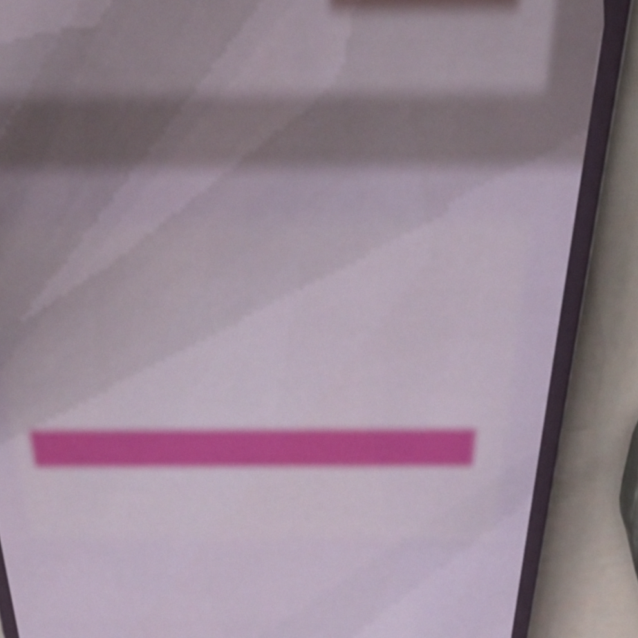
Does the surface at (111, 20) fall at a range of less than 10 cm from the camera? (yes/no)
Yes
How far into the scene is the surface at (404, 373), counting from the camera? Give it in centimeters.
9.3 cm
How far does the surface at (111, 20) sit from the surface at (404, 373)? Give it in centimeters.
5.1 cm
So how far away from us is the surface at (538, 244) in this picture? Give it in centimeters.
8.7 cm
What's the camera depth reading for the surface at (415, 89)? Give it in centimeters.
8.1 cm
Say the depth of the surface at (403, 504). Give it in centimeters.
10.0 cm
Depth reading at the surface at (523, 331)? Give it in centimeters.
9.1 cm
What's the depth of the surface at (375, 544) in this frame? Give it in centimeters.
10.2 cm
